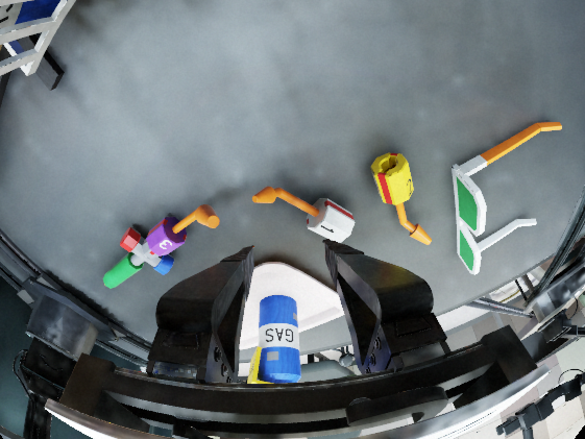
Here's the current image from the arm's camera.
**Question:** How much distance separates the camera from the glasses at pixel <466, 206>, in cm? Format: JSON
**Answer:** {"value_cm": 17.2}

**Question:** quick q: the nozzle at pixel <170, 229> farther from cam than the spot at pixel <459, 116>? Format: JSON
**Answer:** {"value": true}

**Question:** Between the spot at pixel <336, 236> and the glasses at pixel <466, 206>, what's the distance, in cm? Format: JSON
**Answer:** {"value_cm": 11.2}

